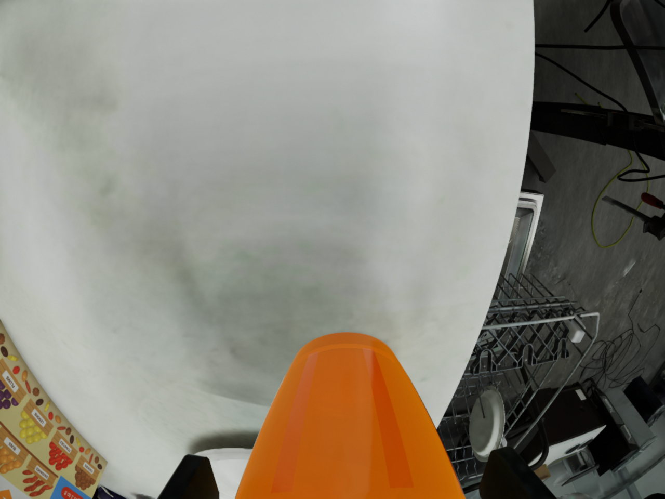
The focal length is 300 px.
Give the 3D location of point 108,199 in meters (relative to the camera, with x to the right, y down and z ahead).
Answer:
(-0.094, -0.021, 0.101)

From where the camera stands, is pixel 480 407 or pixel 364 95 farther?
pixel 480 407

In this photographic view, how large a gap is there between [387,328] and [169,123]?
0.394ft

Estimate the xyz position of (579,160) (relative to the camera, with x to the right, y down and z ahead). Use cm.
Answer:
(100.8, -36.4, 90.4)

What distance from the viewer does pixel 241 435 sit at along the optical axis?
6.79 inches

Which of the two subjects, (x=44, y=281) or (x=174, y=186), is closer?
(x=174, y=186)

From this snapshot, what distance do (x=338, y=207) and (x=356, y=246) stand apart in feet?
0.054

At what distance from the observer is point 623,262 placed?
111.0 cm

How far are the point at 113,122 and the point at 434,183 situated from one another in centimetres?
12.3

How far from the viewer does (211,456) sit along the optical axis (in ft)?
0.530

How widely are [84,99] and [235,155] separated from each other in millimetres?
74

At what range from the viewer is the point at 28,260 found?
0.115m

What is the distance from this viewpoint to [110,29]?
7.1 cm

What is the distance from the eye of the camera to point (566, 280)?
115.2cm

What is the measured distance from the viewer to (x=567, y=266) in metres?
1.118

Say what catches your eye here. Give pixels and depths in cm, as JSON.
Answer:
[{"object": "loose cord", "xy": [586, 47], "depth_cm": 19.3}]

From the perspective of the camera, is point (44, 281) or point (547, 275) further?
point (547, 275)

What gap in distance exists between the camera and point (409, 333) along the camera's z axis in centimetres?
12.9
